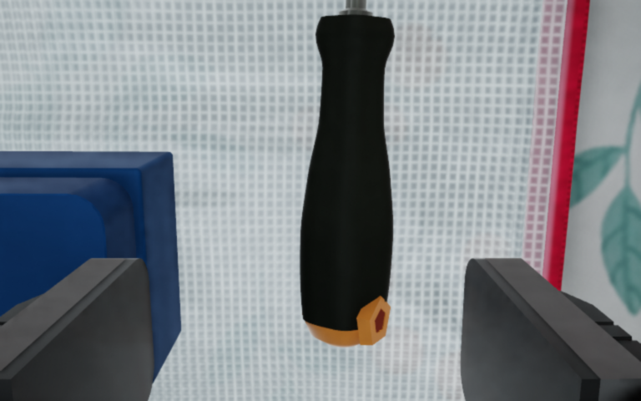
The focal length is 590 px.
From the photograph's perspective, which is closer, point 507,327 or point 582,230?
point 507,327

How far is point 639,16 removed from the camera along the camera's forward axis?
191mm

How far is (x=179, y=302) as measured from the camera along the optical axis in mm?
200

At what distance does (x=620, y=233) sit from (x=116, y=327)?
0.186m

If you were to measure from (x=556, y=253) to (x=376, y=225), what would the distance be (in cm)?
6.5

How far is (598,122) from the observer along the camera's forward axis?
198 millimetres

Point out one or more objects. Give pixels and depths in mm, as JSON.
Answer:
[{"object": "black screwdriver", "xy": [347, 271], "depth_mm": 168}]

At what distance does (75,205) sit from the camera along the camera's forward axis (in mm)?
135

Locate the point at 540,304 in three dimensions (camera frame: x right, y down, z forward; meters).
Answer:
(0.024, 0.012, 0.065)

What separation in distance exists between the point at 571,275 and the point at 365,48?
0.370ft

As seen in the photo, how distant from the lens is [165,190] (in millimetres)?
181

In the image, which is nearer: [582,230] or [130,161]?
[130,161]

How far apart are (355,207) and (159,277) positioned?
0.062 meters

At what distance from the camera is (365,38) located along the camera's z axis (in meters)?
0.161

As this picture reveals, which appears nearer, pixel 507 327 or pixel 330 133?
pixel 507 327

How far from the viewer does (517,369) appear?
0.064 metres

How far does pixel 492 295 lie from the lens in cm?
7.3

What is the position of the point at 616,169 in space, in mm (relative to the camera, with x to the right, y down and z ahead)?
(101, -11, 201)
